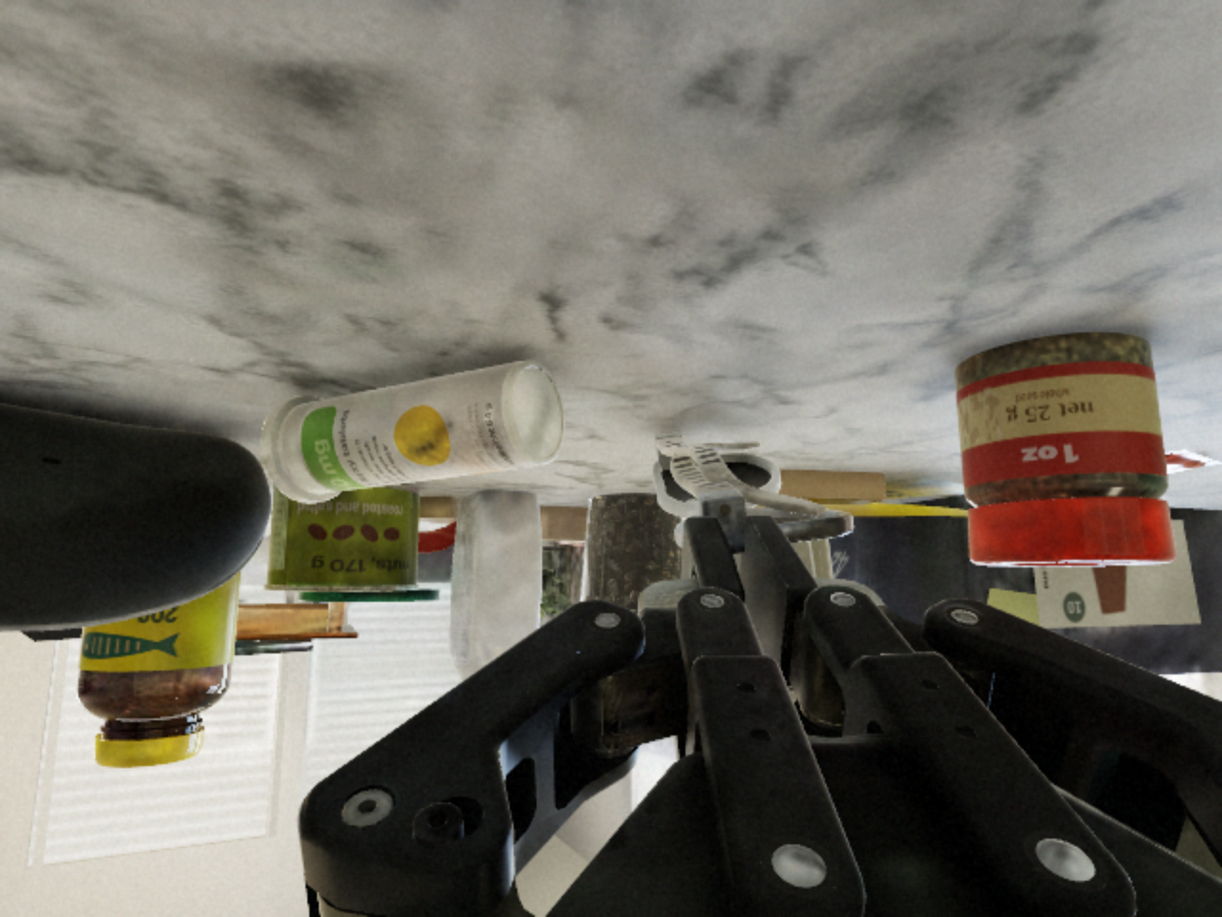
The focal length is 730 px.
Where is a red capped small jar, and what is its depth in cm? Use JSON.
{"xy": [1039, 446], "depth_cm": 17.2}
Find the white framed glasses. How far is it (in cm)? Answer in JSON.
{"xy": [728, 499], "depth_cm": 16.5}
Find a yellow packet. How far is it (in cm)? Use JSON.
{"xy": [944, 490], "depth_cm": 44.3}
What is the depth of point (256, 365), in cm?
20.3
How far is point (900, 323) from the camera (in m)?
0.17
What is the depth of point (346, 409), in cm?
20.8
